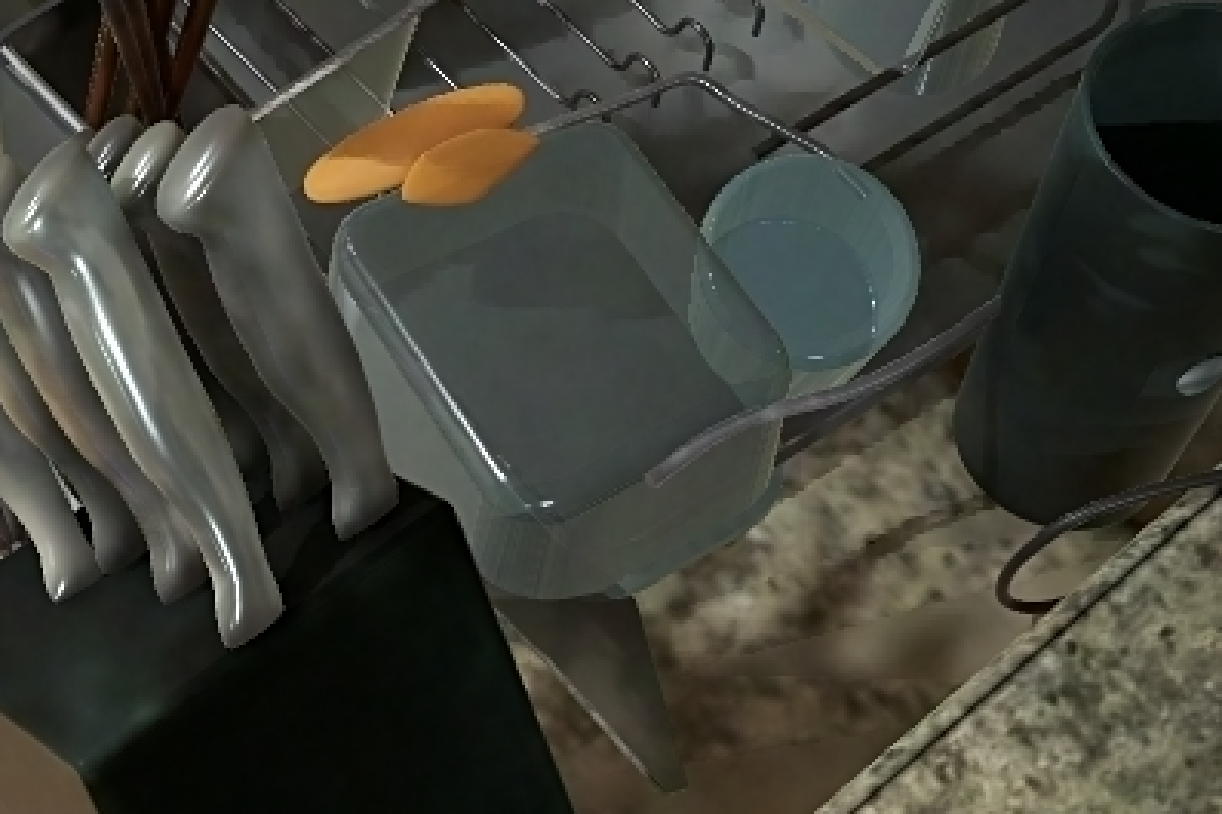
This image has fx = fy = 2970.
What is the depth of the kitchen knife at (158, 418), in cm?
79.2
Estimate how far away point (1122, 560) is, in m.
0.972
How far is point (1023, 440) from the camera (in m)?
1.052
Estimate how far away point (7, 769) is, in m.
0.844
